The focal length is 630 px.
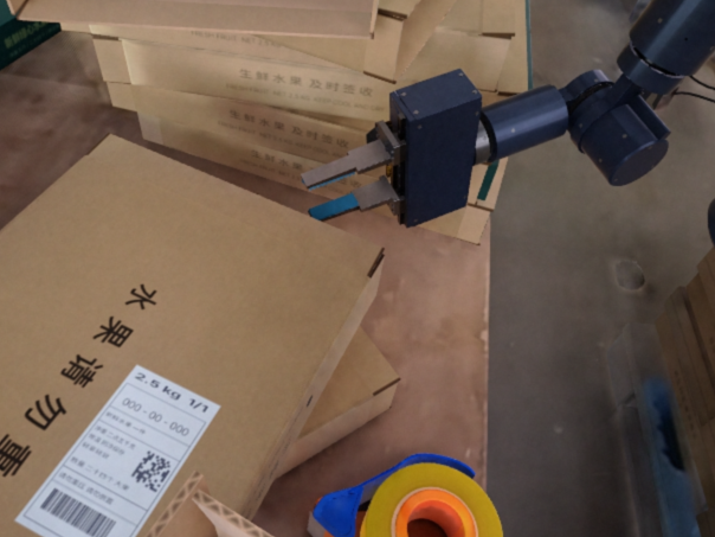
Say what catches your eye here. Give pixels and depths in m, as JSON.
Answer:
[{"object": "stacked box", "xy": [348, 89], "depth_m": 0.776}, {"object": "tape dispenser", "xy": [386, 524], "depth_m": 0.597}]

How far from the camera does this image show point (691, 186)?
2113mm

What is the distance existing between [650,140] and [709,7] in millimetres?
124

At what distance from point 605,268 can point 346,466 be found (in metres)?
1.41

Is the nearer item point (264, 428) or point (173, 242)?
point (264, 428)

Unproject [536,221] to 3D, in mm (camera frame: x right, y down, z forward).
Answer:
(559, -148, 1950)

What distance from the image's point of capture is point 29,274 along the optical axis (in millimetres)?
532

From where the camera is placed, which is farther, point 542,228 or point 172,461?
point 542,228

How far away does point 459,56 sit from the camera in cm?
71.5

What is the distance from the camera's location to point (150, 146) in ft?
3.12

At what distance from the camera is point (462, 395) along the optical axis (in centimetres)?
75.1

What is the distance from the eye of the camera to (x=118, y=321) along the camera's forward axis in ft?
1.68

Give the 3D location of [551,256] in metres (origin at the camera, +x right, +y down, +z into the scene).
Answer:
(0.579, -0.035, 1.869)

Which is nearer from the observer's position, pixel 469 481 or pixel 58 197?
pixel 58 197

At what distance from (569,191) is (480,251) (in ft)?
4.21

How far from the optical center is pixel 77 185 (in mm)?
596

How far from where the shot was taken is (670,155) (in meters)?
2.20

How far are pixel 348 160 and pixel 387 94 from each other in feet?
0.72
